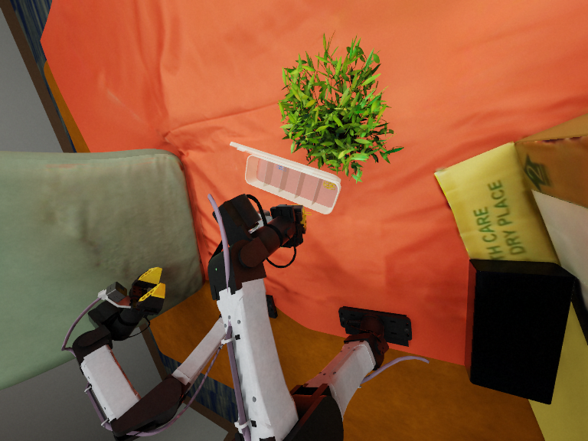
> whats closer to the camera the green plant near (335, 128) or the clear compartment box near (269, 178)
Comparing how far the green plant near (335, 128) and the clear compartment box near (269, 178) are from the camera, the nearer is the green plant.
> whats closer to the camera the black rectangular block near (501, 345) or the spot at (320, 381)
Comparing how far the black rectangular block near (501, 345) and the spot at (320, 381) are from the camera, the nearer is the spot at (320, 381).
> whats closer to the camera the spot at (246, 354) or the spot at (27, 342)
Comparing how far the spot at (246, 354) and the spot at (27, 342) are from the camera, the nearer is the spot at (246, 354).
